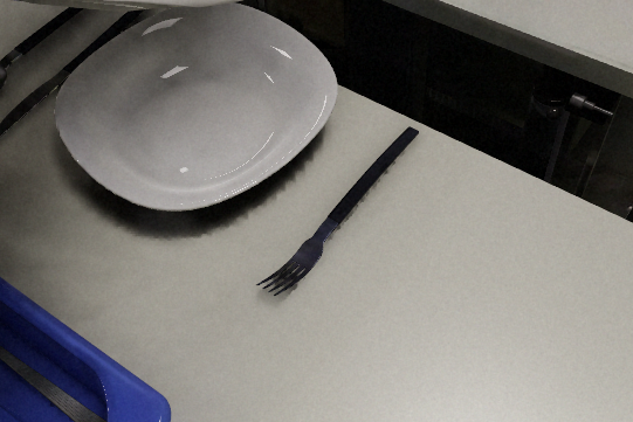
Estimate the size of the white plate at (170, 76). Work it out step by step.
True size ~ 21.2 cm
Edges: (89, 175), (301, 34)
Apparent size = sqrt((301 - 89)**2 + (175 - 34)**2) = 255 px
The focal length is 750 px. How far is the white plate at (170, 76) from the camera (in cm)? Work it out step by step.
Distance = focal length * true size / apparent size = 750 * 21.2 / 255 = 62.4 cm
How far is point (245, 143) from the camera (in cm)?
61.3
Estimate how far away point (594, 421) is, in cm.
47.1
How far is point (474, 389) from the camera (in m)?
0.49
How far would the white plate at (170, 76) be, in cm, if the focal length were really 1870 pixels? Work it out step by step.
Distance = focal length * true size / apparent size = 1870 * 21.2 / 255 = 155.5 cm
